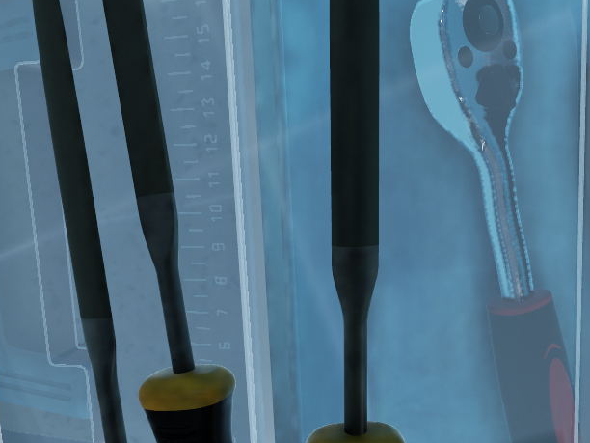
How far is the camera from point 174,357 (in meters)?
0.11

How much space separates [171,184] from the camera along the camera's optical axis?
0.360ft

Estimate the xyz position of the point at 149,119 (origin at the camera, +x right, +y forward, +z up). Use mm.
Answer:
(-25, 109, 18)

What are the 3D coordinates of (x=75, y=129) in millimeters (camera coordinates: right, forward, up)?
(-39, 114, 16)

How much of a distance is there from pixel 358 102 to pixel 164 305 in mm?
50

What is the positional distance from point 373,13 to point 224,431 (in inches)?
2.97

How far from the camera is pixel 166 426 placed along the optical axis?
0.11 m

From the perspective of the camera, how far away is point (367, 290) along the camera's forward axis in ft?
0.32

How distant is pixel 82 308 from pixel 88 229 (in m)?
0.01

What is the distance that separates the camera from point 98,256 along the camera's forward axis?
0.12 m

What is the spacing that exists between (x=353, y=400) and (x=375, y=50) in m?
0.06

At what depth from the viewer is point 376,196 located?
0.319 feet

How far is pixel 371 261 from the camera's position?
0.322 feet

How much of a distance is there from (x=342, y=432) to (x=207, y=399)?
0.078 ft

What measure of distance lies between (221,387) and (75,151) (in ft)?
0.16

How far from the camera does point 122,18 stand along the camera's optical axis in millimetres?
109

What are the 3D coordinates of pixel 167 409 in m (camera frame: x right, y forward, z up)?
(-0.022, 0.108, -0.033)

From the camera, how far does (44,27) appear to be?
0.11m
